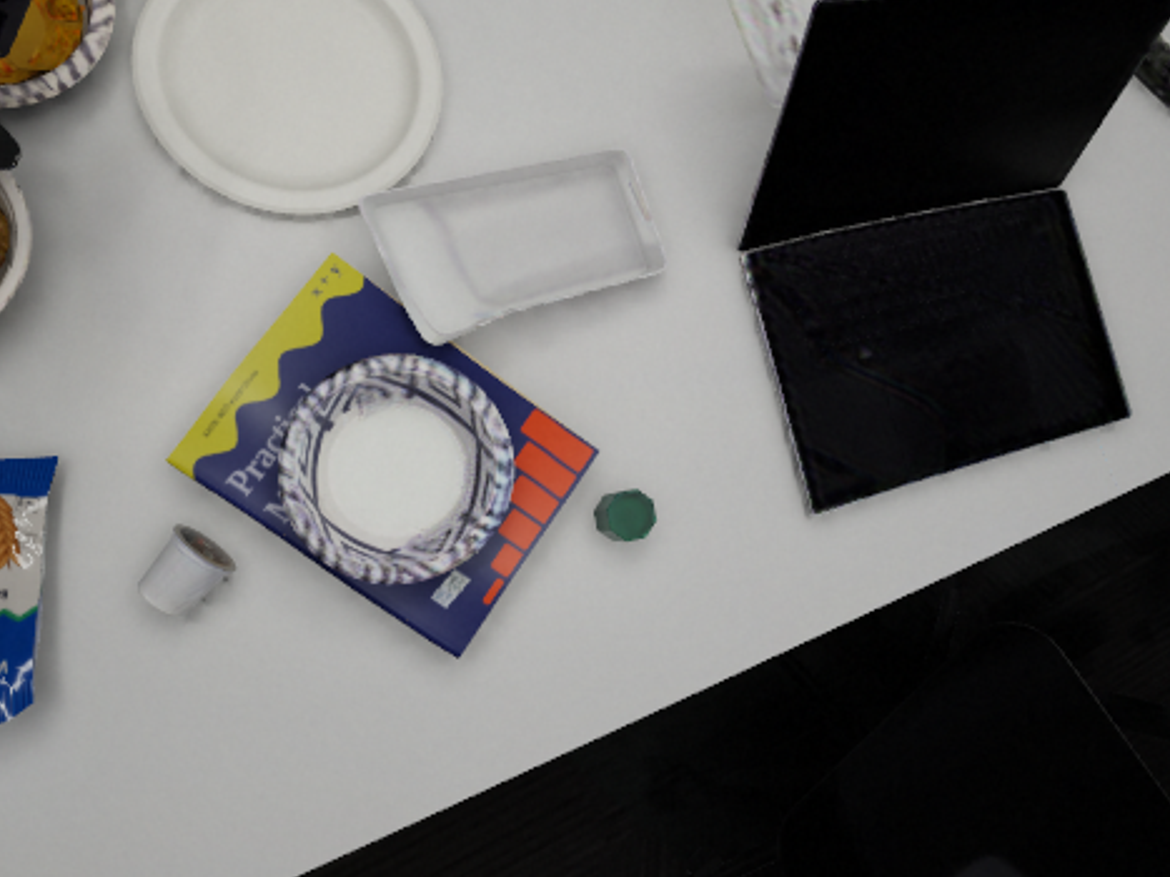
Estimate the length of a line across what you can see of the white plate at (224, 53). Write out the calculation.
Physical size: about 22.0 cm
Edge pixels: (133, 75), (440, 75)
Apparent size = 440 - 133 = 307 px
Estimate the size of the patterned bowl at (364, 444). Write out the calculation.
Physical size: about 15.2 cm
Edge pixels: (278, 468), (513, 468)
Apparent size = 513 - 278 = 235 px
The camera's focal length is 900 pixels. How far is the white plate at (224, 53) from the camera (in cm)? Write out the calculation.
Distance = focal length * physical size / apparent size = 900 * 22.0 / 307 = 64.5 cm
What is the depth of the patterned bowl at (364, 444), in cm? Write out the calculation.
Distance = focal length * physical size / apparent size = 900 * 15.2 / 235 = 58.2 cm
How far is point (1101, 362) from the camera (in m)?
0.85
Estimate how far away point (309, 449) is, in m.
0.60
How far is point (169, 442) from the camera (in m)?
0.64
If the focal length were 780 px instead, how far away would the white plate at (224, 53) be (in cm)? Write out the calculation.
Distance = focal length * physical size / apparent size = 780 * 22.0 / 307 = 55.9 cm
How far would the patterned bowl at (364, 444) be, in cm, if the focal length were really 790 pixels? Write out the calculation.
Distance = focal length * physical size / apparent size = 790 * 15.2 / 235 = 51.1 cm
